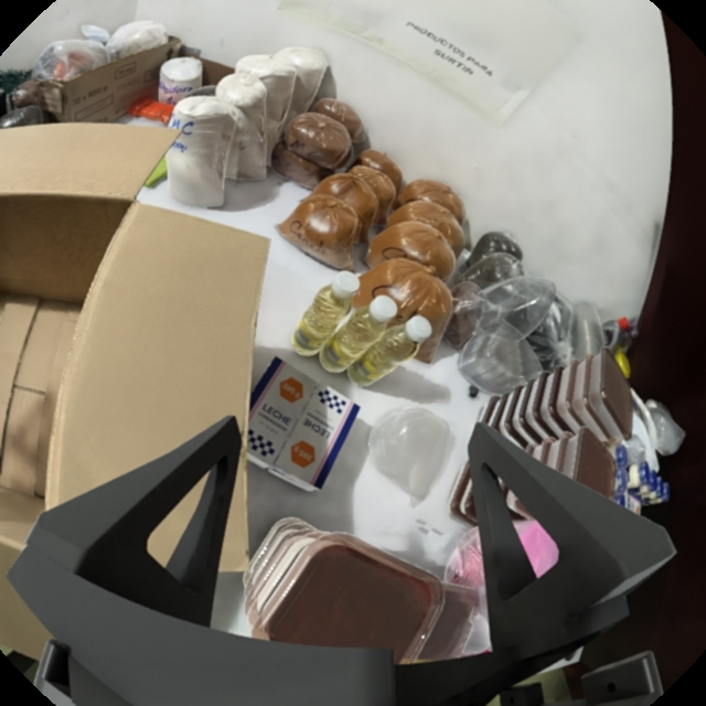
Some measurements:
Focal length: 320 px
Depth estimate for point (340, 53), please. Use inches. 18.5
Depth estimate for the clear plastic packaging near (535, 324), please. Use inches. 22.1
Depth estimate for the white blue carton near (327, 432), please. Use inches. 14.4
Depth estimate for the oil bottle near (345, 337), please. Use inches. 15.9
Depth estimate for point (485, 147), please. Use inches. 21.7
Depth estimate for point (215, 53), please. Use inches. 19.8
